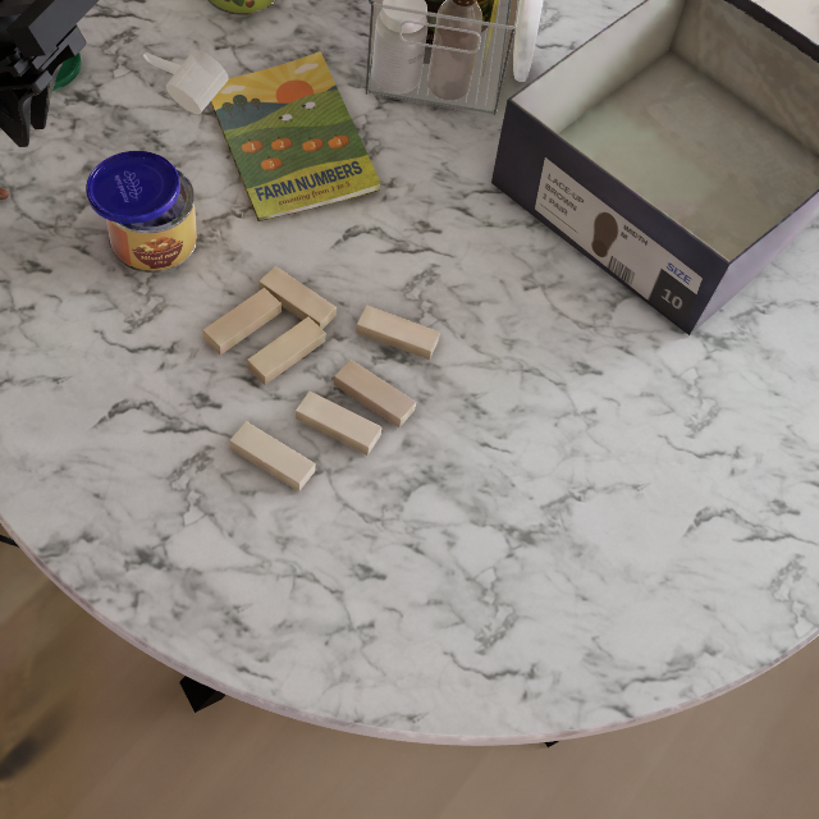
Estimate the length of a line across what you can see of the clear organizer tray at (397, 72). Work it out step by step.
Real size ~ 14.4 cm
Endpoints: (368, 52), (507, 57)
Apparent size = sqrt((507 - 368)**2 + (57 - 52)**2) = 139 px
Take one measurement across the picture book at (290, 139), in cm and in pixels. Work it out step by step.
Real size ~ 13.3 cm
Endpoints: (234, 162), (350, 115)
Apparent size = sqrt((350 - 234)**2 + (162 - 115)**2) = 125 px
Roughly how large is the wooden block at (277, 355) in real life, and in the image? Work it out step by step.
Real size ~ 7.8 cm
Endpoints: (253, 374), (319, 326)
Apparent size = sqrt((319 - 253)**2 + (374 - 326)**2) = 82 px
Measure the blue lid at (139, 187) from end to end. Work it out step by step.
Real size ~ 8.8 cm
Endpoints: (86, 187), (180, 187)
Apparent size = 180 - 86 = 94 px
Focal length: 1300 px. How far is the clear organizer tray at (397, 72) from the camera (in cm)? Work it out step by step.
Distance from the camera = focal length * real size / apparent size = 1300 * 14.4 / 139 = 134.7 cm
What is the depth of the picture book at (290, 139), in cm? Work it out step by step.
Distance from the camera = focal length * real size / apparent size = 1300 * 13.3 / 125 = 138.3 cm
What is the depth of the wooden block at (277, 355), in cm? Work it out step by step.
Distance from the camera = focal length * real size / apparent size = 1300 * 7.8 / 82 = 123.7 cm
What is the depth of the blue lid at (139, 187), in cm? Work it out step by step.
Distance from the camera = focal length * real size / apparent size = 1300 * 8.8 / 94 = 121.7 cm
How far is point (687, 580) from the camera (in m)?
1.127
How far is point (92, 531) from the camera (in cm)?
109.9
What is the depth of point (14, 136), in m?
1.140
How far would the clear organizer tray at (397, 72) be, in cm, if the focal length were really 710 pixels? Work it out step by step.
Distance from the camera = focal length * real size / apparent size = 710 * 14.4 / 139 = 73.6 cm
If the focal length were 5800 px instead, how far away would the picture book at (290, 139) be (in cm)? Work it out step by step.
Distance from the camera = focal length * real size / apparent size = 5800 * 13.3 / 125 = 617.1 cm
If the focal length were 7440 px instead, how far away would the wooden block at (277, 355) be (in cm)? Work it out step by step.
Distance from the camera = focal length * real size / apparent size = 7440 * 7.8 / 82 = 707.7 cm
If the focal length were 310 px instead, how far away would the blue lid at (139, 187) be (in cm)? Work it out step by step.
Distance from the camera = focal length * real size / apparent size = 310 * 8.8 / 94 = 29.0 cm
